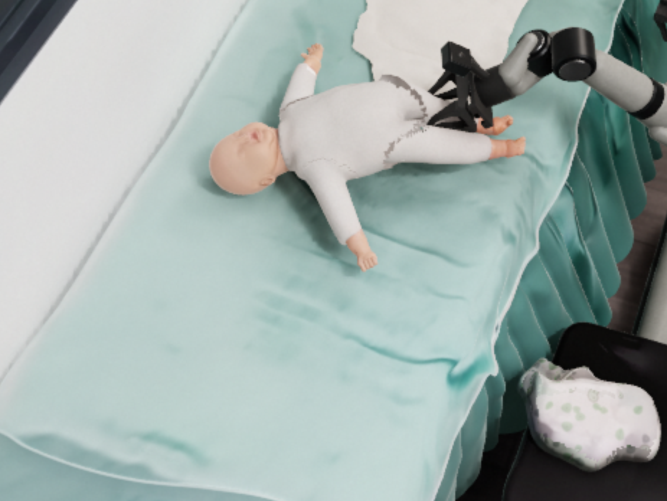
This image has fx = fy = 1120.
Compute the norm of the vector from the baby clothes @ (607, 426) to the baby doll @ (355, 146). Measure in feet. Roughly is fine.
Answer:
They're about 2 feet apart.
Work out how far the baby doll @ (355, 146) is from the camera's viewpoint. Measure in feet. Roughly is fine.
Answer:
6 feet.
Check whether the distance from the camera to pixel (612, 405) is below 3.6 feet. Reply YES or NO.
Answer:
NO
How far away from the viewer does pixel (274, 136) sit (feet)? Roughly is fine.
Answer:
It's 6 feet away.
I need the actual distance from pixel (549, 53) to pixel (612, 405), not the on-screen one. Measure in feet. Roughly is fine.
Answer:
I'd say 2 feet.
